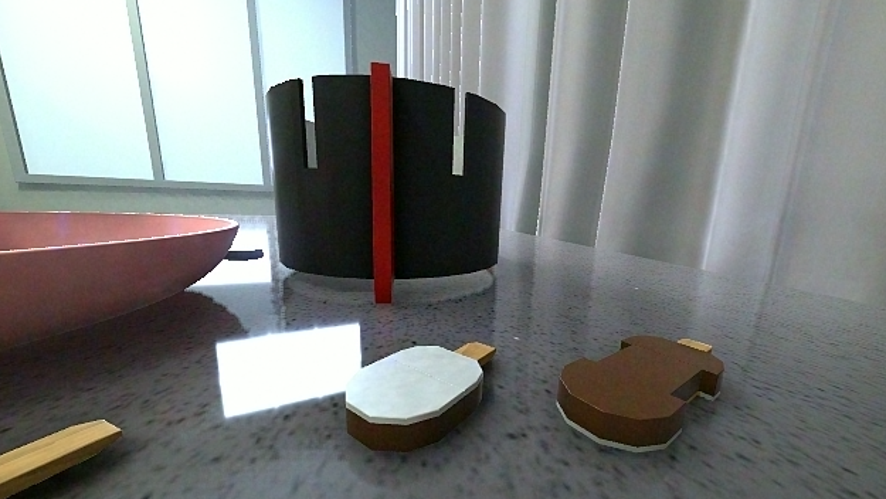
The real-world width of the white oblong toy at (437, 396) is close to 3.1 cm.
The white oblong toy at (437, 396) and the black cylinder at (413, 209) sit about 12.1 cm from each other.
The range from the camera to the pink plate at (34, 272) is 8.1 cm.
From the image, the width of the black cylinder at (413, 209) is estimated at 13.7 cm.
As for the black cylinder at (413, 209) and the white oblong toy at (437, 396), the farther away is the black cylinder.
